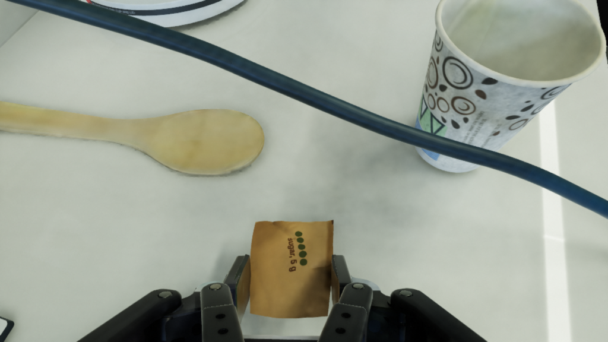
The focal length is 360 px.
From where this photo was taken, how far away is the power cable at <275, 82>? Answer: 17.0 centimeters
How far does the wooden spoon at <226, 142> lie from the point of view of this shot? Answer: 29.7 centimeters
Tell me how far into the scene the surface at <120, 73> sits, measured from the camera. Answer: 34.5 centimeters
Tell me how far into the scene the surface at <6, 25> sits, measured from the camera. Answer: 37.1 centimeters
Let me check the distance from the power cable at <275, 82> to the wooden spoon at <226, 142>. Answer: 13.8 centimeters
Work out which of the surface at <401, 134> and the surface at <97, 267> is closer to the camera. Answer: the surface at <401, 134>
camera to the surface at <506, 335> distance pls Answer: 22.1 centimeters
